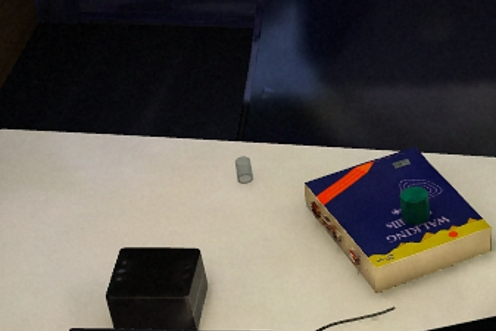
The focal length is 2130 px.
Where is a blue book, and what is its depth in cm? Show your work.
Position in the image: (353, 194)
Endpoints: (334, 240), (458, 194)
Size in pixels = √((458 − 334)² + (240 − 194)²) = 132 px
True size ≈ 19.5 cm
Depth = focal length × true size / size in pixels = 2130 × 19.5 / 132 = 314.7 cm
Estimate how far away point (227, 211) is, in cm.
318.5
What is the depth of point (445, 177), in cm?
320.6
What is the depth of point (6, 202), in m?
3.251
